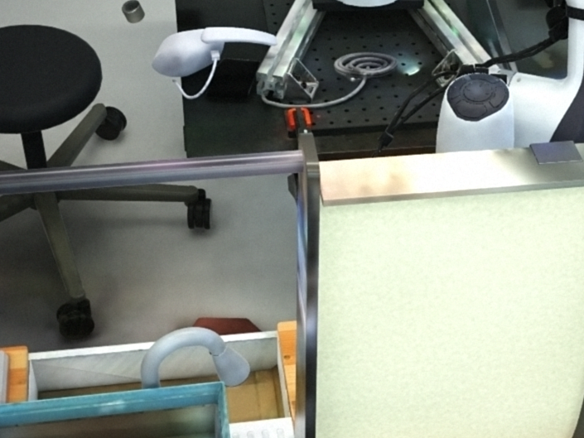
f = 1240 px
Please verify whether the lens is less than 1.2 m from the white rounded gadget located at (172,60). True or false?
False
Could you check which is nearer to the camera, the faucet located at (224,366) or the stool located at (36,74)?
The faucet
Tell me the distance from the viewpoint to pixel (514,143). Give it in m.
1.41 m
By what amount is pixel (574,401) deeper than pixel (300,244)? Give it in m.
0.22 m
